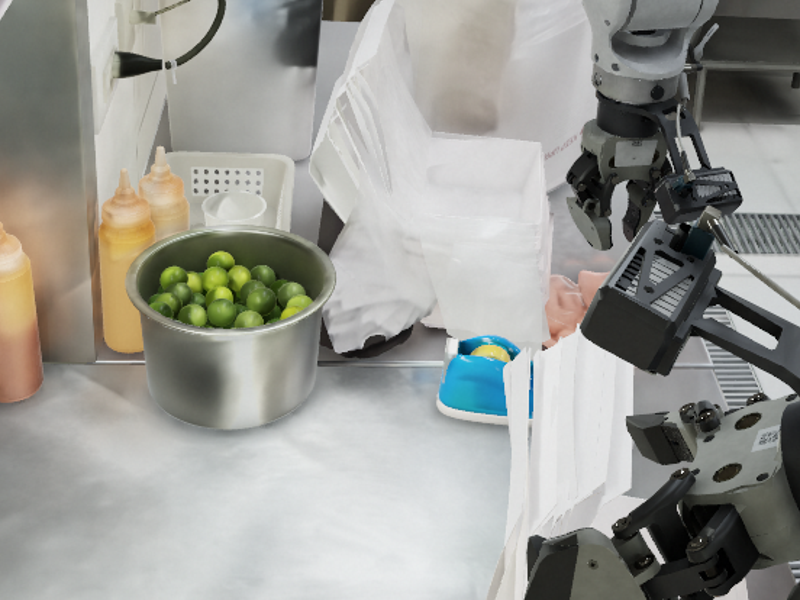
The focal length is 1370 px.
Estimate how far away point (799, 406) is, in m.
0.555
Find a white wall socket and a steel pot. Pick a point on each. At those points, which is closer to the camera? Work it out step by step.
White wall socket: pixel (115, 52), depth ≈ 133.7 cm
Steel pot: pixel (231, 396), depth ≈ 117.7 cm
Comparison: 117.7 < 133.7
Answer: steel pot
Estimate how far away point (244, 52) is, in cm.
158.4
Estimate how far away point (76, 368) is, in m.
1.258
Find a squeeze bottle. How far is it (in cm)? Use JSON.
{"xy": [0, 373], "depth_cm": 118.7}
